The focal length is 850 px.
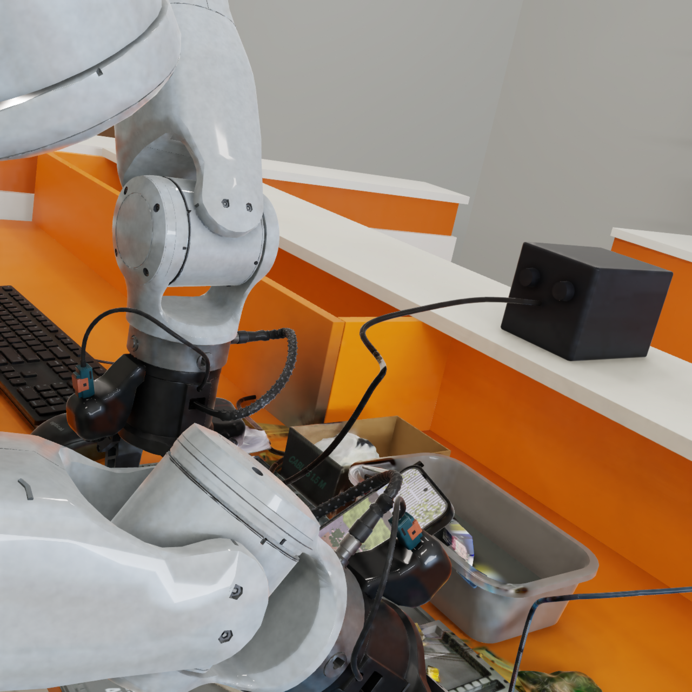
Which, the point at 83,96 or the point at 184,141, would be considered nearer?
the point at 83,96

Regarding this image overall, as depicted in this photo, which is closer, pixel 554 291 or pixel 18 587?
pixel 18 587

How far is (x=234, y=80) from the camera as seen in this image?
602mm

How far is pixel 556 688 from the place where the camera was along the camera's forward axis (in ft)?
2.093

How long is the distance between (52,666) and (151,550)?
0.052 meters

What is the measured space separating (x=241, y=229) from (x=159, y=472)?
0.247 m

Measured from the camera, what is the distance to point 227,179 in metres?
0.571

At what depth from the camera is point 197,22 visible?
1.969ft

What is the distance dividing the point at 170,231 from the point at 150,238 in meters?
0.017

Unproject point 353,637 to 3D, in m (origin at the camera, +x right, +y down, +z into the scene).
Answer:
(0.004, 0.142, 0.414)

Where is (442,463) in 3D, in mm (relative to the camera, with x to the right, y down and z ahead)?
(99, 121, 875)

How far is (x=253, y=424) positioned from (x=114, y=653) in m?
0.695

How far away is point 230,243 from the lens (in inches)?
23.09

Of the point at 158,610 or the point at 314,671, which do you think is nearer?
the point at 158,610

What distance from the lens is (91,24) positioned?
1.006 ft

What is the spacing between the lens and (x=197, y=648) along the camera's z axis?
32.9cm

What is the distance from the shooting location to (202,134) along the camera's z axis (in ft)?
1.876
